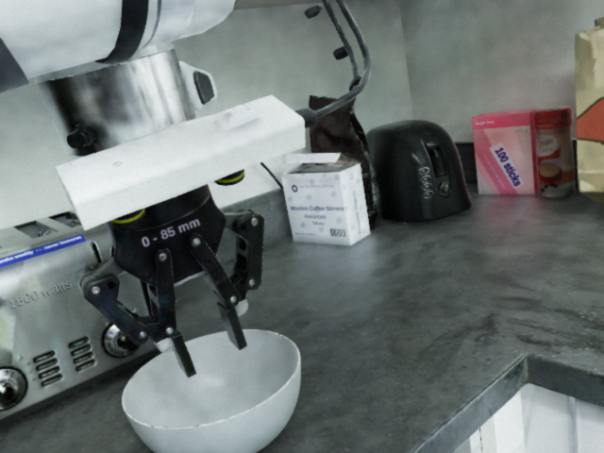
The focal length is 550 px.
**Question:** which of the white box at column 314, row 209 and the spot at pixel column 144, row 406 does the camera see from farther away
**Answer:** the white box at column 314, row 209

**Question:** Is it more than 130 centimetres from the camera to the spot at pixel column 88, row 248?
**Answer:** no

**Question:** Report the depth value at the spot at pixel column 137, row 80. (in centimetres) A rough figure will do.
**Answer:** around 32 centimetres

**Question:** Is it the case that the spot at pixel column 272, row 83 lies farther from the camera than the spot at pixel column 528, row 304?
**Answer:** yes

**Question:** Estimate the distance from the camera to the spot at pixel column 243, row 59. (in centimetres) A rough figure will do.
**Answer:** around 107 centimetres

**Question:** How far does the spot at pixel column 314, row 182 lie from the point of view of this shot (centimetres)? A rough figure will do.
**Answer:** around 103 centimetres

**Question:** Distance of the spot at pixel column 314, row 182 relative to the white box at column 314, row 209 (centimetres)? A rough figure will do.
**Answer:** around 5 centimetres

